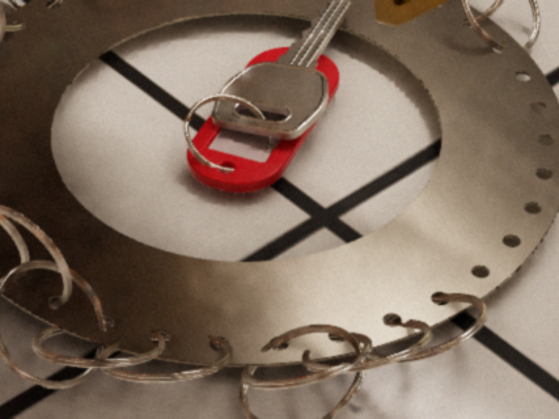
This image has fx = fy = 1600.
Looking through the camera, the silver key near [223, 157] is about 0.343 m away.
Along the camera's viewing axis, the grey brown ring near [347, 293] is 0.312 m out.
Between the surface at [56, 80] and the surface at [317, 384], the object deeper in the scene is the surface at [56, 80].
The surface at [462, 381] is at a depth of 0.302 m.
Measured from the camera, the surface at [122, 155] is 0.350 m away.
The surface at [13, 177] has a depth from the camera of 0.337 m.
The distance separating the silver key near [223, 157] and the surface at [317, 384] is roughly 0.064 m.
